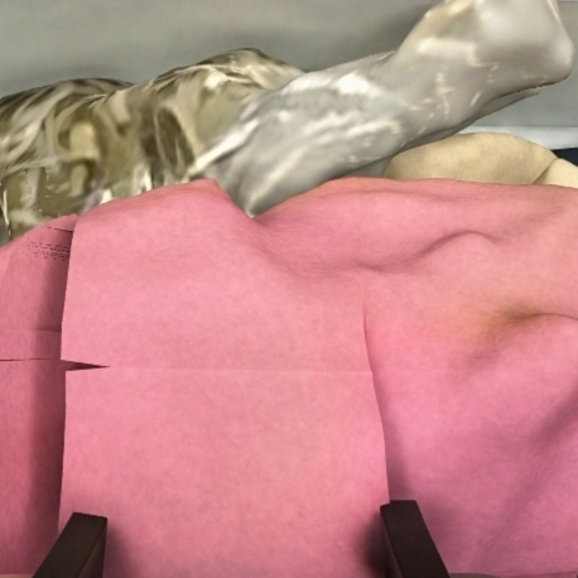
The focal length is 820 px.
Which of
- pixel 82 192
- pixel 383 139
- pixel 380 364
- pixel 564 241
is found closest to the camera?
pixel 380 364

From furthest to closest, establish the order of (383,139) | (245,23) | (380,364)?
(245,23) > (383,139) > (380,364)

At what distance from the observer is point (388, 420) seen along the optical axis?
16.5cm

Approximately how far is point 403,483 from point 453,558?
1.9 centimetres

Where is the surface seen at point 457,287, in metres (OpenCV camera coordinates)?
(0.037, 0.000, 0.181)

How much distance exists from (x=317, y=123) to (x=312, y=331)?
110 mm

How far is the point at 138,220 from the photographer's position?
6.74 inches

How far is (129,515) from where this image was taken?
145 millimetres

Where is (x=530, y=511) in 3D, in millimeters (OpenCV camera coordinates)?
(52, 48, 179)

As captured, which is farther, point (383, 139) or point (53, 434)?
point (383, 139)

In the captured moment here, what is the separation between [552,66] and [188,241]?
13.0 centimetres

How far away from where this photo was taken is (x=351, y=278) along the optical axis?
0.577 ft

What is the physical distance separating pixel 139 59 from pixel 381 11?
0.327ft

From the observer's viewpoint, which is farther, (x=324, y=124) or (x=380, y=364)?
(x=324, y=124)

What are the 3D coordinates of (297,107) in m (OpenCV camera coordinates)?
(0.003, -0.056, 0.255)

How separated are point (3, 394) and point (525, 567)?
12.2cm

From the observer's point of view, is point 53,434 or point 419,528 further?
point 53,434

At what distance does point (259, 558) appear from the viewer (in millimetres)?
139

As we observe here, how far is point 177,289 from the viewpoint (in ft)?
0.530

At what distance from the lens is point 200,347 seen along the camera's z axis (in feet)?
0.519

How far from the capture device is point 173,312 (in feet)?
0.525

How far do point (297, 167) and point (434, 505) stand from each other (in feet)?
0.413

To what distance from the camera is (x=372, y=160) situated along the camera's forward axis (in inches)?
10.25
